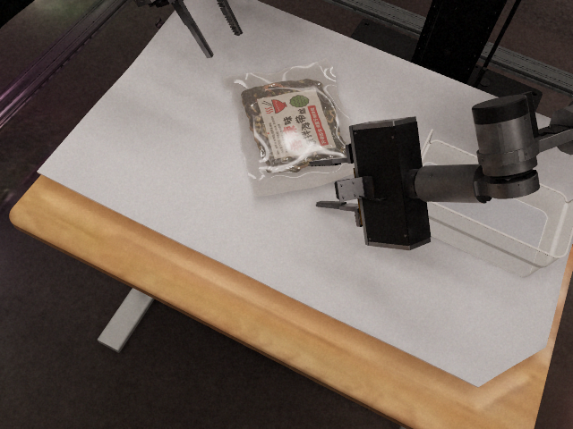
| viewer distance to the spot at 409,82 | 1.033 meters |
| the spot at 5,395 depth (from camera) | 1.348 meters |
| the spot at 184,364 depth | 1.411 meters |
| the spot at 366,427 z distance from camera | 1.369 meters |
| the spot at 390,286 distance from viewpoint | 0.839 meters |
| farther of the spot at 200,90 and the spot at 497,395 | the spot at 200,90 |
